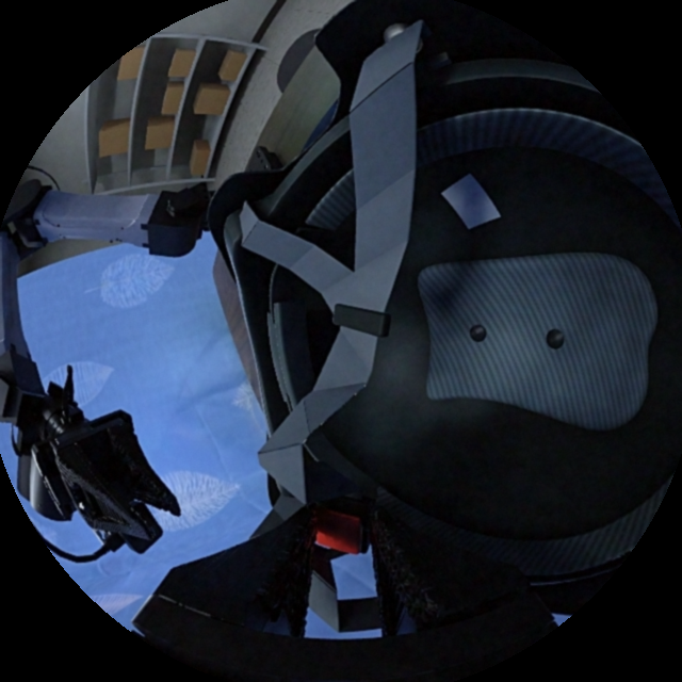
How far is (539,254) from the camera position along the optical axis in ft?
0.297

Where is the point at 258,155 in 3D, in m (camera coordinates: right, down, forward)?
(-0.111, -0.249, 0.253)

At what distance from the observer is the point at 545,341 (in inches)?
4.04

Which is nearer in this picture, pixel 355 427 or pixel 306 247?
pixel 306 247

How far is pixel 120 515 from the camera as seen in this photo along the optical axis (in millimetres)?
77

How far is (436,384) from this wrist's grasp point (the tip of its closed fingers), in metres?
0.099

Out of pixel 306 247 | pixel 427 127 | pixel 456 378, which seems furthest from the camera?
pixel 456 378

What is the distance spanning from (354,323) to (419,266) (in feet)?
0.266

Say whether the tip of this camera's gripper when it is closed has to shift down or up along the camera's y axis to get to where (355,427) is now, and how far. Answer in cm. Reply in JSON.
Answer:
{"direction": "up", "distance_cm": 1.9}

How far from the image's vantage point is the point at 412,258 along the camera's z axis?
0.139m

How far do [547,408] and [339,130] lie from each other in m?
0.164

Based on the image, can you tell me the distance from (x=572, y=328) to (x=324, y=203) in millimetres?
136

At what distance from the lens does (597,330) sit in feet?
0.236

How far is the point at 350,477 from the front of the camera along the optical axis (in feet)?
0.414

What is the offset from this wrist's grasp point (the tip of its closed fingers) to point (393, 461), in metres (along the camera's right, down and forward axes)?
(0.033, 0.000, 0.051)

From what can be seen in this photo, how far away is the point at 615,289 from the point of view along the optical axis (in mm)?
56

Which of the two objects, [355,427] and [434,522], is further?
[355,427]

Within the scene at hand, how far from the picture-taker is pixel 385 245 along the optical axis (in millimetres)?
73

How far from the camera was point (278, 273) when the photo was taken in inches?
4.78

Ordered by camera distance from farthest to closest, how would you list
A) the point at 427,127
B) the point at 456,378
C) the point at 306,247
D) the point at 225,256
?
1. the point at 456,378
2. the point at 225,256
3. the point at 306,247
4. the point at 427,127

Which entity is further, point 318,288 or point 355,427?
point 355,427

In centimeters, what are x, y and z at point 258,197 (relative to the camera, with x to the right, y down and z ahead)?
(-4.1, -7.1, 10.4)

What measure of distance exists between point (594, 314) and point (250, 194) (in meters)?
0.175

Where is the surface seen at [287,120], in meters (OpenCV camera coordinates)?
(-0.073, -0.300, 0.238)

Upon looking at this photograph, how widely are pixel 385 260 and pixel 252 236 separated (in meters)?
0.060

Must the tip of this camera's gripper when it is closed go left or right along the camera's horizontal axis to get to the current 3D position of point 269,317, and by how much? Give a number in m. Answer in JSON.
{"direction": "left", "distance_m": 0.042}

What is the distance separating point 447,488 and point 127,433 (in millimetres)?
222
